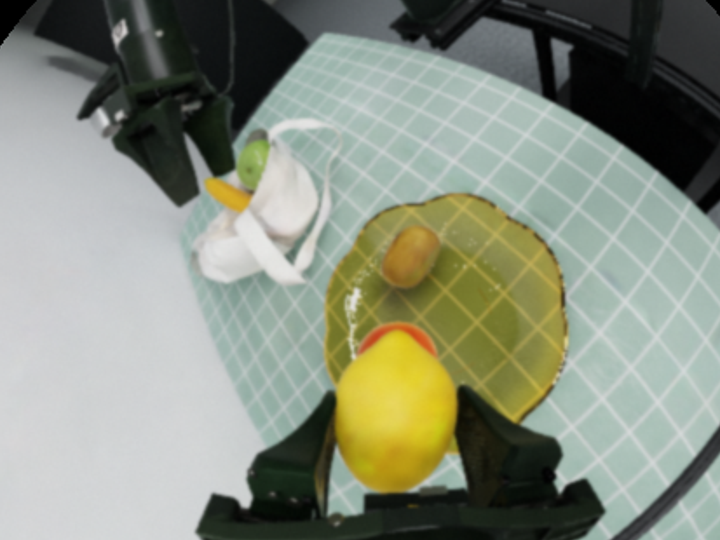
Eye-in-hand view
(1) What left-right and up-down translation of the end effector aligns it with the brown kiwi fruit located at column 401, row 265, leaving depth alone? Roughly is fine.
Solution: 0.02 metres to the right and 0.04 metres up.
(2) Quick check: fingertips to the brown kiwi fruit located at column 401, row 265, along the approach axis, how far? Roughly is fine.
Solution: It's 0.15 metres.
